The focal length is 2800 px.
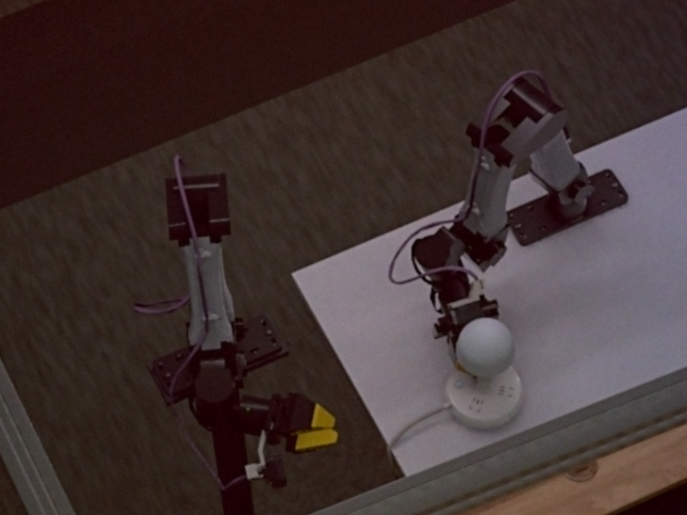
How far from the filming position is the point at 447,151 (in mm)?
5340

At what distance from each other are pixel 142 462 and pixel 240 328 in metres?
0.773

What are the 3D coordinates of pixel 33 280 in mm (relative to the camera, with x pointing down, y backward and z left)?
(42, -5212, 577)

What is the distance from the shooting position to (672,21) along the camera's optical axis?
5490mm

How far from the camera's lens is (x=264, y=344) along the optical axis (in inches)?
173.78

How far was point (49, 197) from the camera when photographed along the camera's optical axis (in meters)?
5.312

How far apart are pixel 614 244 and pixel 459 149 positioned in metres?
0.882

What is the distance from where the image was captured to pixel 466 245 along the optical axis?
434.0cm

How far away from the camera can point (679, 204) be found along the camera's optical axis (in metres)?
4.544

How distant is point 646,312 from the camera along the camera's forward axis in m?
4.435

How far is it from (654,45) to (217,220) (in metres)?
1.641

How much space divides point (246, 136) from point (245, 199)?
0.144m

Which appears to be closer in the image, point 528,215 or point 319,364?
point 528,215

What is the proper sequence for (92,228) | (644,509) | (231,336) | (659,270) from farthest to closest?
(92,228) → (644,509) → (659,270) → (231,336)

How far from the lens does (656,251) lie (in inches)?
177.01

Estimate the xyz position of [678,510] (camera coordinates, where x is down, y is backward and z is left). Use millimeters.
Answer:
(444, -4909, -587)

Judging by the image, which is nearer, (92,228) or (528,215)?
(528,215)

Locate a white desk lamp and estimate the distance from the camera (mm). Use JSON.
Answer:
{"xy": [482, 394], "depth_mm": 4324}
